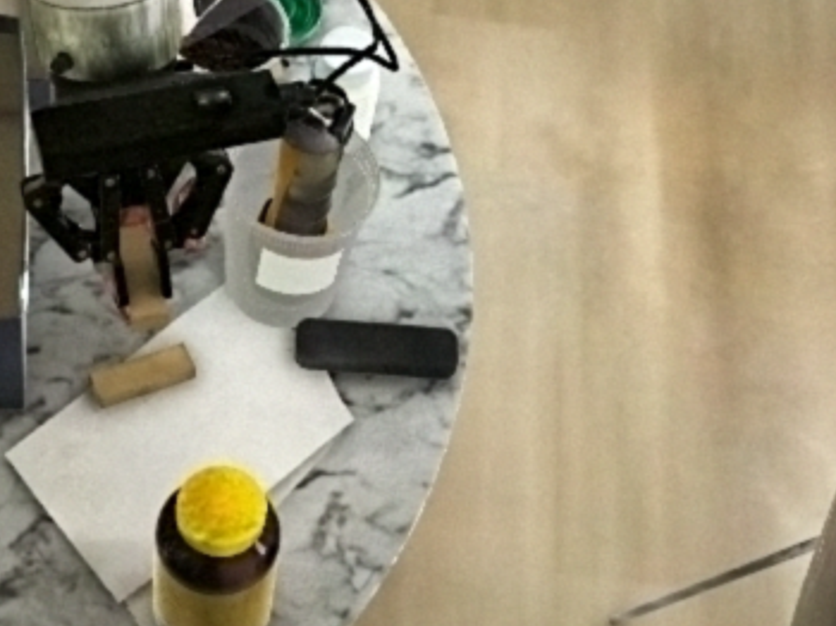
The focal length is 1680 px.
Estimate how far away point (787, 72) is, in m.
2.48
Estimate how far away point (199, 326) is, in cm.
128.0
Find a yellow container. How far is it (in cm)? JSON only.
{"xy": [194, 598], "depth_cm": 106.7}
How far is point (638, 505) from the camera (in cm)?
210.9
